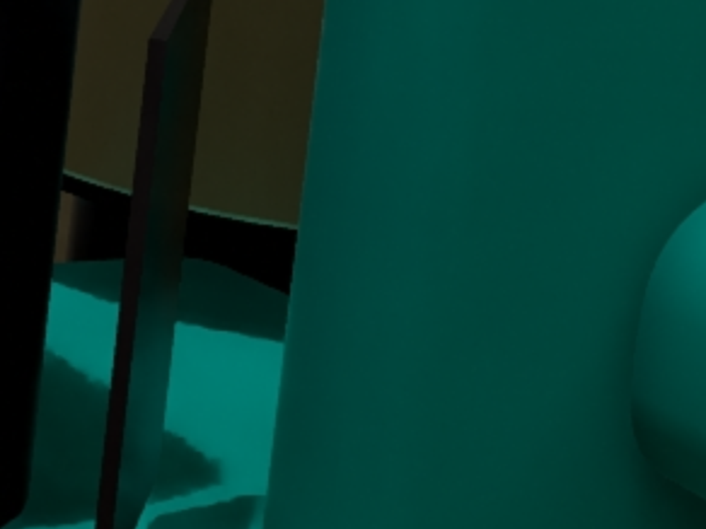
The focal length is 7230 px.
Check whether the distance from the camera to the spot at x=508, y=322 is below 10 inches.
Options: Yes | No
No
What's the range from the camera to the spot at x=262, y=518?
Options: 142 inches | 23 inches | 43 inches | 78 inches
23 inches
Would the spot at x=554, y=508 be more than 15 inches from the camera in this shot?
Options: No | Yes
Yes
